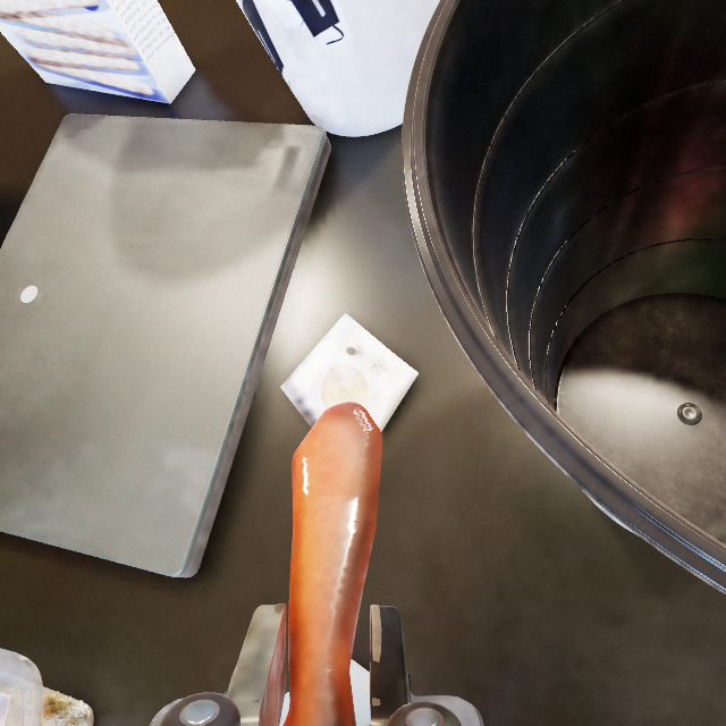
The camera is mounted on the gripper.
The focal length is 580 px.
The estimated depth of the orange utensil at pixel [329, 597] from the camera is thirteen centimetres.
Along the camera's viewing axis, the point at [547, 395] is thirty-four centimetres out.
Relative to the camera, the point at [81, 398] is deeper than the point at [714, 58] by twenty centimetres.
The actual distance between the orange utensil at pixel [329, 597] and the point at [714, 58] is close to twenty-eight centimetres.
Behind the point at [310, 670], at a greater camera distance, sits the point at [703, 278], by twenty-five centimetres.
